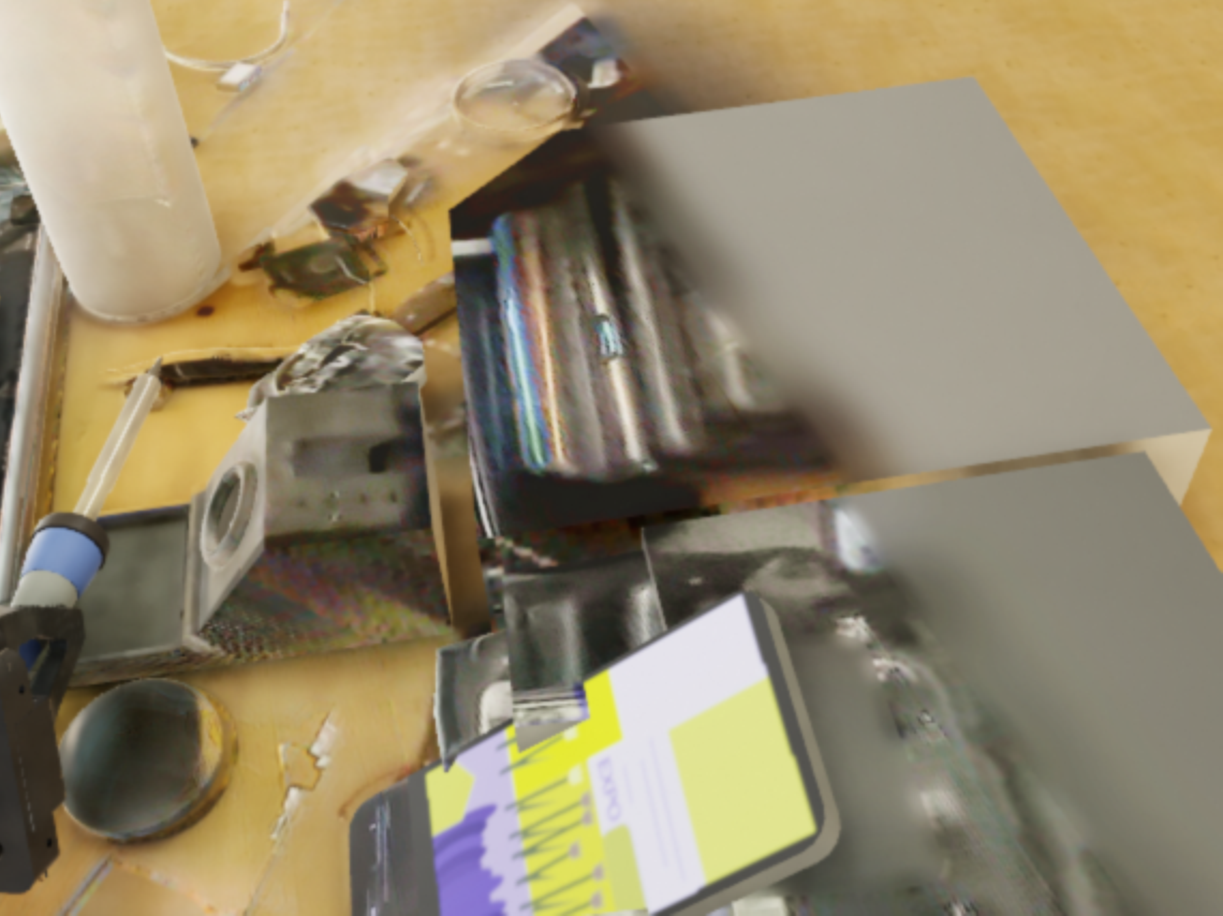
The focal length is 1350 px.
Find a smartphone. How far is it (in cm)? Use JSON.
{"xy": [681, 717], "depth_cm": 37.6}
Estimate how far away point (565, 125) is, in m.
0.717
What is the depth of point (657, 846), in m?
0.360
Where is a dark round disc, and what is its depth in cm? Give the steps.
Location: (157, 726)
Edge pixels: (136, 680), (149, 834)
Span in the image = sqrt((149 - 136)^2 + (834 - 680)^2) = 155 px
Actual span: about 5.5 cm
Distance = focal length * actual span / span in the image = 1350 * 5.5 / 155 = 47.9 cm
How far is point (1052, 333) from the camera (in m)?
0.492
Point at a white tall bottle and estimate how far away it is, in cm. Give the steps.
Location: (46, 82)
Edge pixels: (0, 113), (162, 49)
Span in the image = sqrt((162 - 0)^2 + (113 - 49)^2) = 174 px
Actual span: about 7.2 cm
Distance = focal length * actual span / span in the image = 1350 * 7.2 / 174 = 55.9 cm
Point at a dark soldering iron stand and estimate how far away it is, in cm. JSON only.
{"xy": [295, 507], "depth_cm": 45.8}
